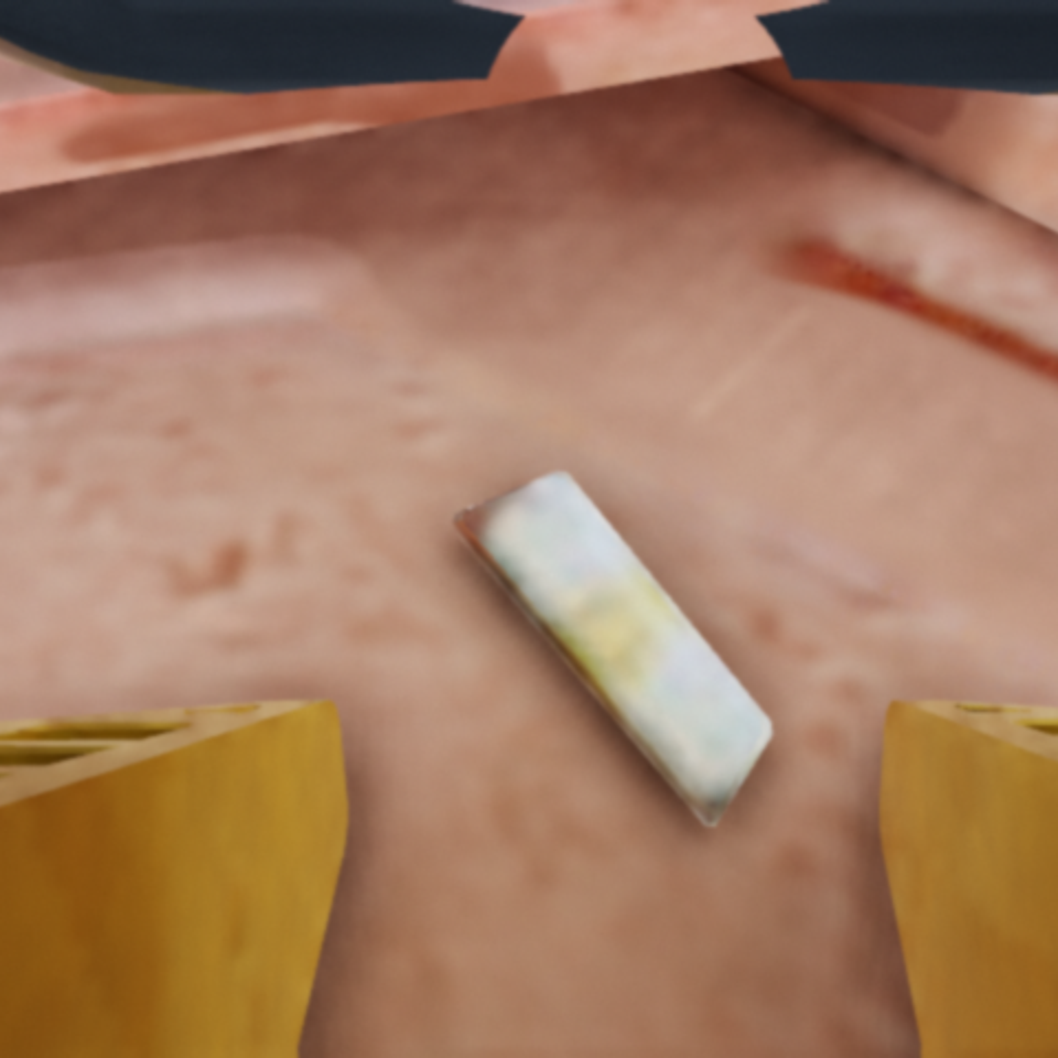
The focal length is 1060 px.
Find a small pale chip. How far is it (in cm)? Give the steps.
Pixel: (591, 598)
Edges: (503, 493), (744, 777)
Apparent size = √((744 - 503)² + (777 - 493)²) = 372 px
True size ≈ 4.0 cm
Depth = focal length · true size / apparent size = 1060 · 4.0 / 372 = 11.4 cm
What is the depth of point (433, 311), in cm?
13.3
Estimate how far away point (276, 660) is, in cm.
11.4
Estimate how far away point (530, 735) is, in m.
0.111
